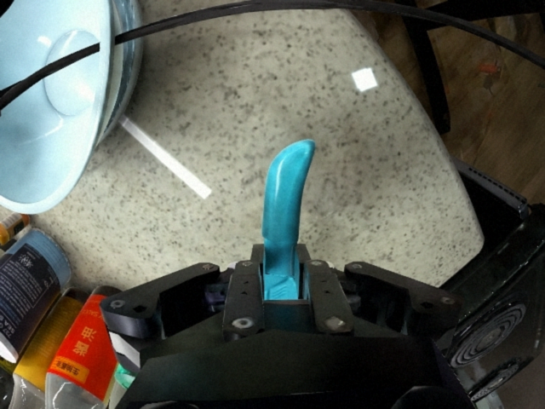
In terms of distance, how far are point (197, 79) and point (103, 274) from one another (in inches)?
9.39

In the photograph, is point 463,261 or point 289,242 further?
point 463,261

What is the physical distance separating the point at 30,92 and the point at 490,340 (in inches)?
25.76

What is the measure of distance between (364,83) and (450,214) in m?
0.164

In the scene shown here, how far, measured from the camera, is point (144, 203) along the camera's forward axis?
214mm

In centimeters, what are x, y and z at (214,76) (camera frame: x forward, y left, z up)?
(17.1, 4.3, 9.3)

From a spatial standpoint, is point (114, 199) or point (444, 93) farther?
point (444, 93)

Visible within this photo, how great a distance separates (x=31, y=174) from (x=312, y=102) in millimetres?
232

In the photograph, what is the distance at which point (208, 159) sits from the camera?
0.652 ft

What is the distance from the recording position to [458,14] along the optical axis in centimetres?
47.7

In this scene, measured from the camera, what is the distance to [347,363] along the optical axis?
0.093 feet

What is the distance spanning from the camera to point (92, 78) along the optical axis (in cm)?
15.6

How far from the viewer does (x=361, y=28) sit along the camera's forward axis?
15.9cm

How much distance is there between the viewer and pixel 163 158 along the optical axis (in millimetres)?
197

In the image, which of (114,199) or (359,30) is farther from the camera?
(114,199)

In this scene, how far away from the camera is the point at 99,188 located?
0.206 m

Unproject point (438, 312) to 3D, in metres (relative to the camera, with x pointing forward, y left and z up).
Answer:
(0.068, -0.054, -0.035)
